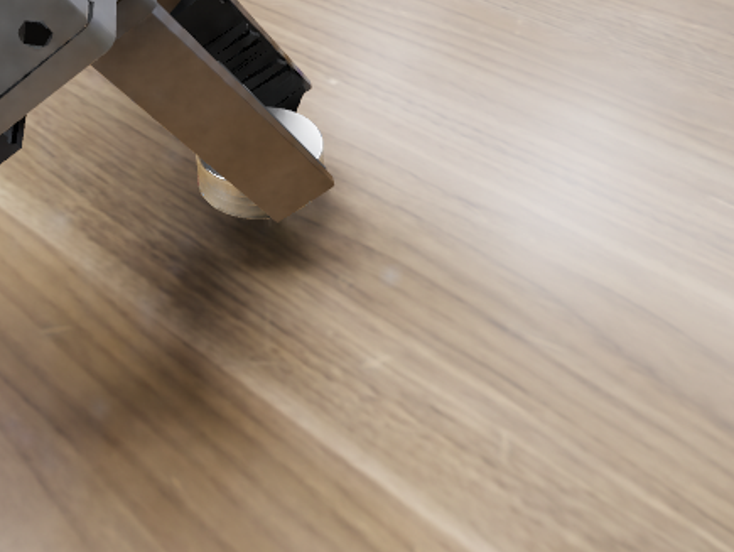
### Is distance camera to pixel 93,250 smaller than 60 centimetres? True or false?
True

### What is the Euclidean distance between pixel 270,4 and pixel 19,498?
23.5 centimetres

### I want to know how far pixel 164,93 is from the camera.
23.2 centimetres

### If I'm looking through this camera, how far away is pixel 341,363?
26.4 centimetres

### Tell me the distance from the viewpoint to pixel 270,4.
39.3 centimetres

### Which one is more in the foreground, pixel 171,137 or pixel 19,498?
Pixel 19,498

### how far between pixel 93,250 and pixel 164,93
7.7 centimetres

### how far away is pixel 520,443 from the camera in this shot
24.8 centimetres

